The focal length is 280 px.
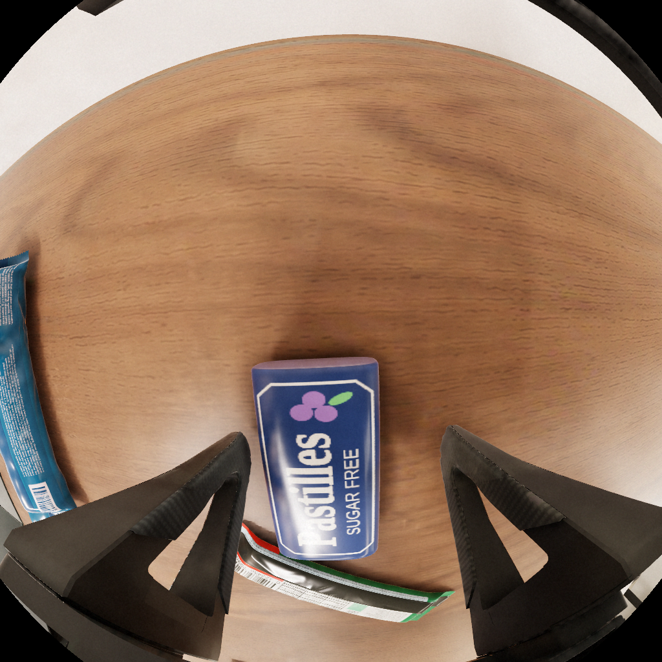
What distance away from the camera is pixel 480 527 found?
0.210ft

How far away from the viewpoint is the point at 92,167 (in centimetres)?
10.2

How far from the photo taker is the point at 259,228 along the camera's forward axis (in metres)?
0.101

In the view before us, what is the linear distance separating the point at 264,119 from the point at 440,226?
0.089 m

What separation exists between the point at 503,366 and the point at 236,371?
0.349 ft

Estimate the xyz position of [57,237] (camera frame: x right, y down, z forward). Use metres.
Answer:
(-0.158, -0.054, 0.104)

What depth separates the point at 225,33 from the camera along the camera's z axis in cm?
9.8

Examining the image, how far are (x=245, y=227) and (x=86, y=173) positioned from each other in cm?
11.7

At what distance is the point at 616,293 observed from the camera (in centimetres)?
9.7

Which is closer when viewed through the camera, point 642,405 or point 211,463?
point 211,463

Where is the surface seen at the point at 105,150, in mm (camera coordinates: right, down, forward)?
(-127, -102, 101)

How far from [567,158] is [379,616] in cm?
27.0

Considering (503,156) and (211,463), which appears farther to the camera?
(503,156)

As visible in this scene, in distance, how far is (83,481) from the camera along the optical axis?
11.1 cm

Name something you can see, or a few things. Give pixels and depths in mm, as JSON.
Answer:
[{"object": "small blue candy pack", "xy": [333, 489], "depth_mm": 84}]

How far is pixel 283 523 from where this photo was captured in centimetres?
8.6

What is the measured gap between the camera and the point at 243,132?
99 mm
